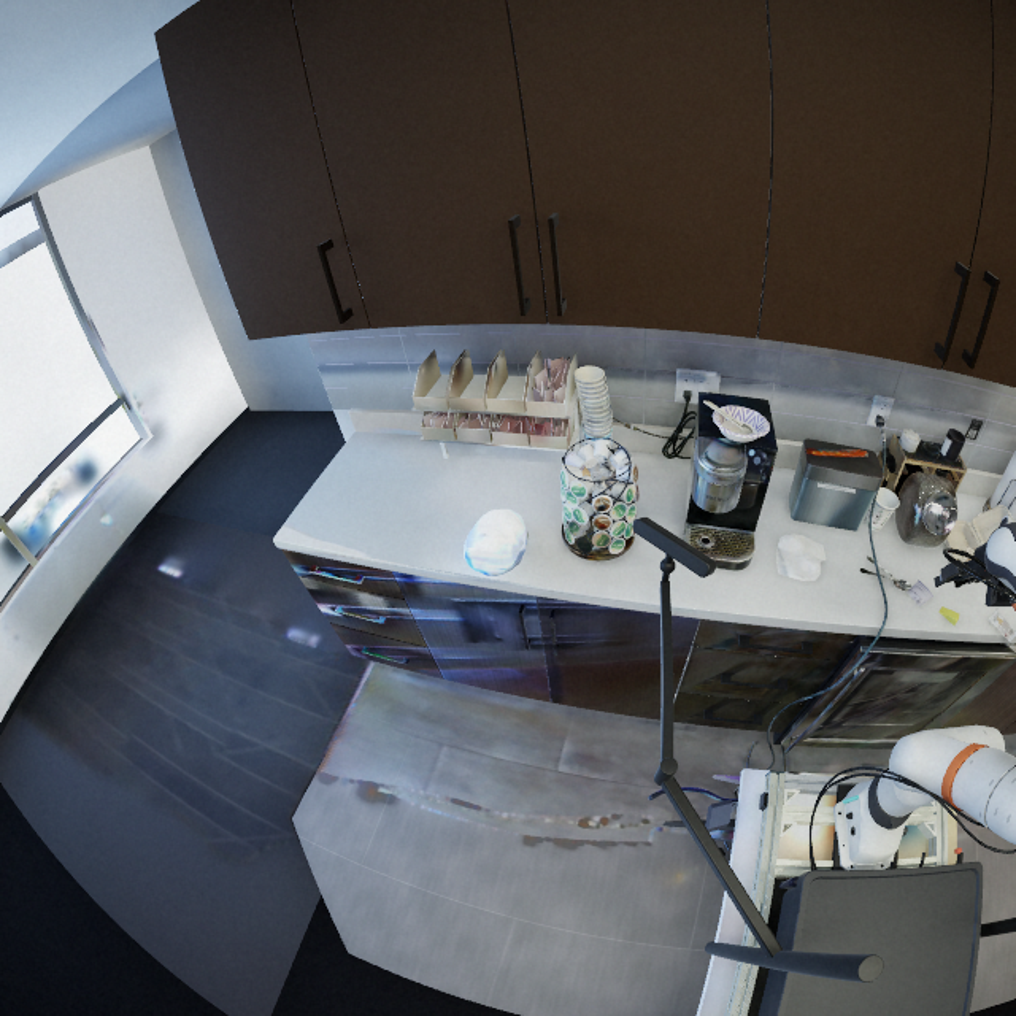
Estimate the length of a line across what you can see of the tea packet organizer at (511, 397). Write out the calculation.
Actual size ~ 27.2 cm
Edge pixels: (495, 355), (498, 445)
Size in the image = sqrt((498 - 495)**2 + (445 - 355)**2) = 90 px
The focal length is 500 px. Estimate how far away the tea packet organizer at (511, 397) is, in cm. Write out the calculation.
Depth = focal length * actual size / size in the image = 500 * 27.2 / 90 = 151.1 cm
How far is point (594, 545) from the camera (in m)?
1.298
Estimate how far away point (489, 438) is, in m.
1.503
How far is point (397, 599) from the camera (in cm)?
160.3
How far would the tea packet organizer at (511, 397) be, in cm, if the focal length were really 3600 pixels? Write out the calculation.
Depth = focal length * actual size / size in the image = 3600 * 27.2 / 90 = 1088.0 cm
